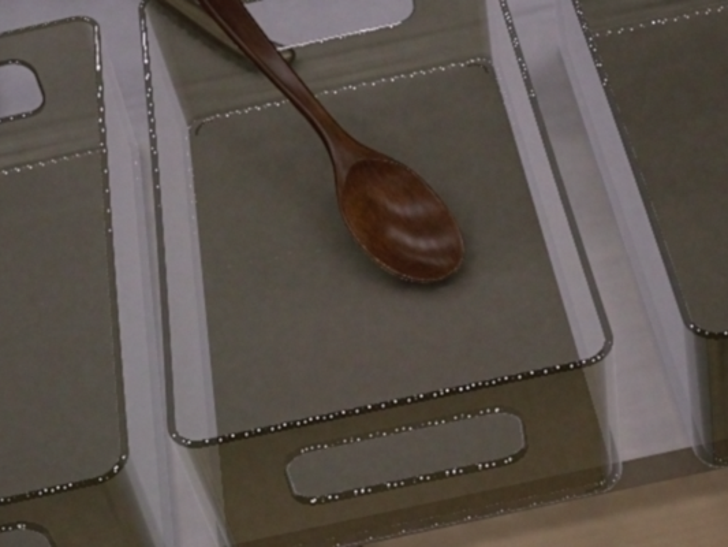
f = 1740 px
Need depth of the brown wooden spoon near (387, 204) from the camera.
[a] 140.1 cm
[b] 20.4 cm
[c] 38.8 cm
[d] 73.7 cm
d
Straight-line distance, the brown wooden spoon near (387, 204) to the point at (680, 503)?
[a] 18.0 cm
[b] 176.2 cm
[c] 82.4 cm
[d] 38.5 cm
a
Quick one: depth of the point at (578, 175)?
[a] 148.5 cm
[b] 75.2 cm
b
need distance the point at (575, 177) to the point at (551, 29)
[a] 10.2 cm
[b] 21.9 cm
a
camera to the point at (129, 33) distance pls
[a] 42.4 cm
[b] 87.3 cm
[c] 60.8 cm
b
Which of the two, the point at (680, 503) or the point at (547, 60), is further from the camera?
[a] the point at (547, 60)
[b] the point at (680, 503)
a
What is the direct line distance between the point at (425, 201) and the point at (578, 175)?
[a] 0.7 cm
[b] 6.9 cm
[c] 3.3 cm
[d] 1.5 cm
b
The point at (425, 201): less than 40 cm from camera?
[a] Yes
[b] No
b
